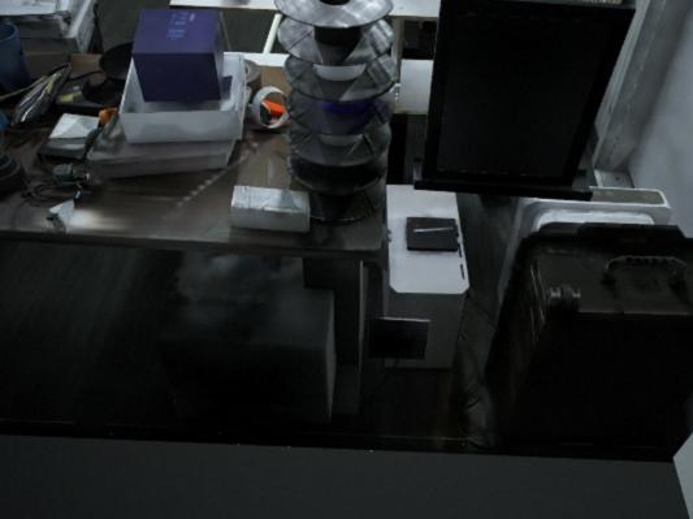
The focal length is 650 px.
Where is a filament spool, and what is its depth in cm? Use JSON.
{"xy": [371, 107], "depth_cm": 123.0}
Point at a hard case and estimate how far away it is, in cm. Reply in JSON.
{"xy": [567, 320], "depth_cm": 140.7}
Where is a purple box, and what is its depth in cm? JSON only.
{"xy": [181, 57], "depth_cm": 123.7}
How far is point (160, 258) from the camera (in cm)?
217.7
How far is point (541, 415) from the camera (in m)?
1.71
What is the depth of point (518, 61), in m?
0.96
